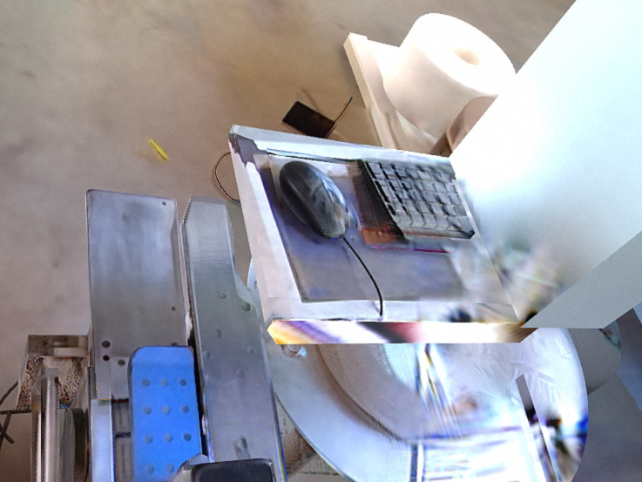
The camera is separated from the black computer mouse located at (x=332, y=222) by 74.7 cm.
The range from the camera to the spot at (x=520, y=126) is 81.9 cm.
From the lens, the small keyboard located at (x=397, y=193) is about 82.9 cm away.
